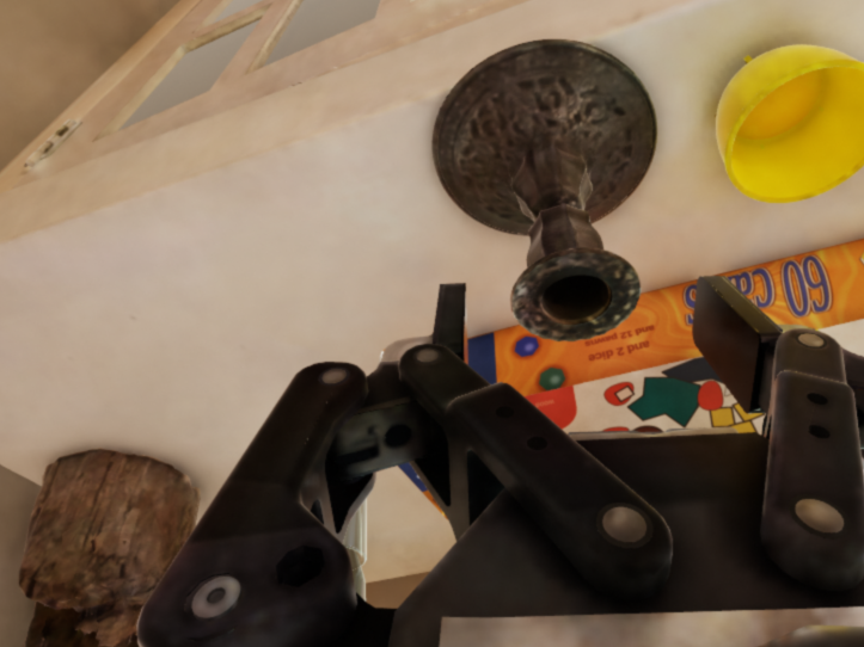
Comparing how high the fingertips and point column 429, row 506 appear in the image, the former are higher.
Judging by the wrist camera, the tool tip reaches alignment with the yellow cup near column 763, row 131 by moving up.
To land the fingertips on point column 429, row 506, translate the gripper 7.0 cm to the left, 28.4 cm down and 20.9 cm forward.
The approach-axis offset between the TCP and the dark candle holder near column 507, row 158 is 7.0 cm.
